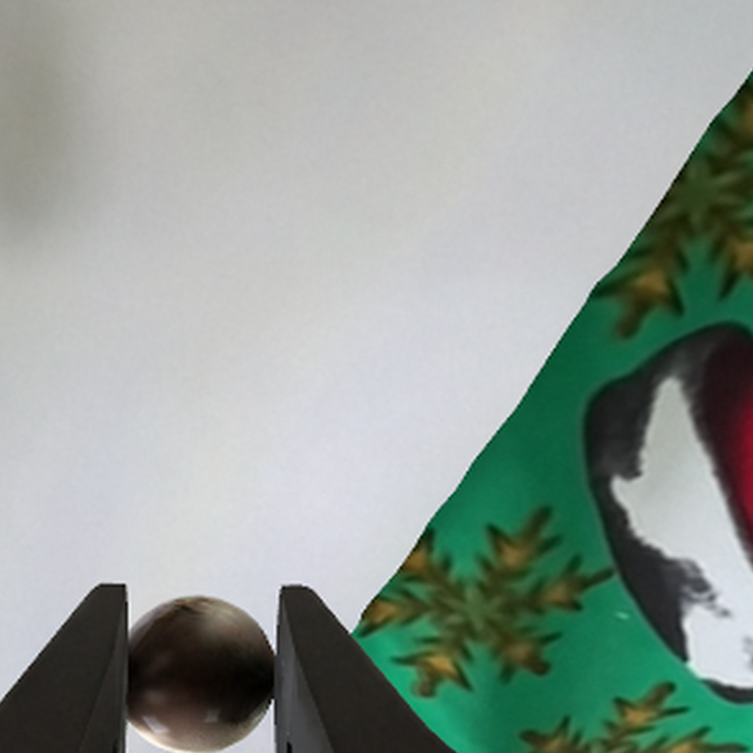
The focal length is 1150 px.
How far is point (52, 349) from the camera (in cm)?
16.6
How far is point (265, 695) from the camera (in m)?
0.115
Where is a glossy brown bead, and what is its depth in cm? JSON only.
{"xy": [211, 687], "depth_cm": 11.1}
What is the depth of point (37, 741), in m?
0.076
